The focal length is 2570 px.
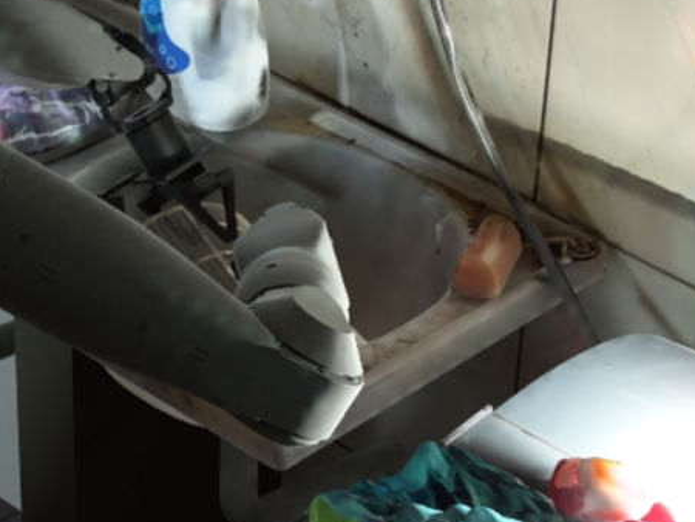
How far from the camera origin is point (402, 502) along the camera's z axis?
225.8 cm

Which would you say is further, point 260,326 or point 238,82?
point 238,82

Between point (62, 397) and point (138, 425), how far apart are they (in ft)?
0.433

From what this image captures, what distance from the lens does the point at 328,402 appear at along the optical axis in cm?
206.6

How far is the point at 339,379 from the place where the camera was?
207.0cm

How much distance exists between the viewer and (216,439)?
319.9cm

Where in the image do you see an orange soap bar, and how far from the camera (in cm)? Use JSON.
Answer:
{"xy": [496, 241], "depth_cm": 267.6}

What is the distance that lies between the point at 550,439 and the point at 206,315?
19.57 inches

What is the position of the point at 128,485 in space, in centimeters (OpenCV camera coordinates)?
(-26.4, 27.1, 310.1)

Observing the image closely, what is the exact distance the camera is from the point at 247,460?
9.505 feet

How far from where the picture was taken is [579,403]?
241.5 cm

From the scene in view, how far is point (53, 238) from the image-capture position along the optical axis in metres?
1.968

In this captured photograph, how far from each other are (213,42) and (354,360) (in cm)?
88.2

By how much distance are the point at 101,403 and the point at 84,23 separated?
487mm

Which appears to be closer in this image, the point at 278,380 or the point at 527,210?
the point at 278,380

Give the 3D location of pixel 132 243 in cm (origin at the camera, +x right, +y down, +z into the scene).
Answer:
(-16.7, -1.4, 199.5)

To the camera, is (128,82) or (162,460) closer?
(128,82)

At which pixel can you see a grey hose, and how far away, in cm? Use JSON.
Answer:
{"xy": [440, 22], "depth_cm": 271.4}

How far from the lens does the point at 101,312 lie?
6.502ft
